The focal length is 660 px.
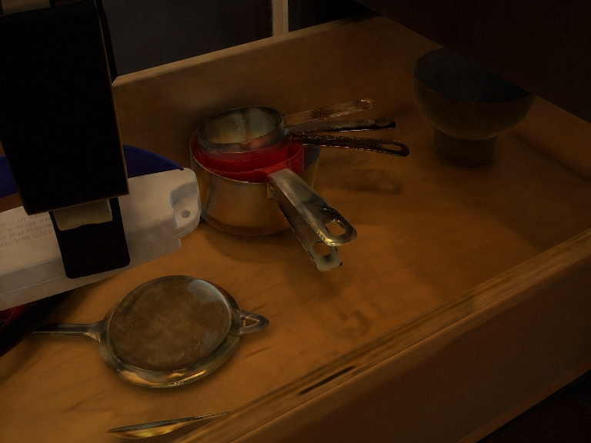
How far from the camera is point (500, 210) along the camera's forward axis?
1.457ft

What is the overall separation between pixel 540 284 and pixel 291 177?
0.541ft

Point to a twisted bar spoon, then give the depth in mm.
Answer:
[133, 432], 290 mm

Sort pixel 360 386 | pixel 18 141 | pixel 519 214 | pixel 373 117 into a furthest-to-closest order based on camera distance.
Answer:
pixel 373 117
pixel 519 214
pixel 360 386
pixel 18 141

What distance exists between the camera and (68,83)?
144 millimetres

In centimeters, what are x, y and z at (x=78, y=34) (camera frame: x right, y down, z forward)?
(-4.5, -3.9, 13.6)

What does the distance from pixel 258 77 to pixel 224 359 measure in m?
0.204

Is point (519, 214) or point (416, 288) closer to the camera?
point (416, 288)

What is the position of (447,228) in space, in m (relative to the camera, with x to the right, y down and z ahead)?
(0.098, 0.005, 0.429)

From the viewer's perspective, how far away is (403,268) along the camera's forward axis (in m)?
0.401

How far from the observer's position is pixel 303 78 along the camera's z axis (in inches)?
18.72

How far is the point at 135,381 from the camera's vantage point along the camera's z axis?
33.1 centimetres

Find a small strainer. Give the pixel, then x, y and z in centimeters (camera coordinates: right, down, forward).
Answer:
[144,338], at (-7.7, 5.9, 33.5)

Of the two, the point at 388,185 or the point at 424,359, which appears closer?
the point at 424,359

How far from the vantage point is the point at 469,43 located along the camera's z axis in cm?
35.5

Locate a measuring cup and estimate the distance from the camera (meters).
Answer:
(226, 131), 0.450 meters

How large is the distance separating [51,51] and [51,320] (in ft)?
0.864

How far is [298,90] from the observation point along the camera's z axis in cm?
47.9

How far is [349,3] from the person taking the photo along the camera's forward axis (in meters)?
0.486

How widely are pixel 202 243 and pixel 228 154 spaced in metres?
0.060
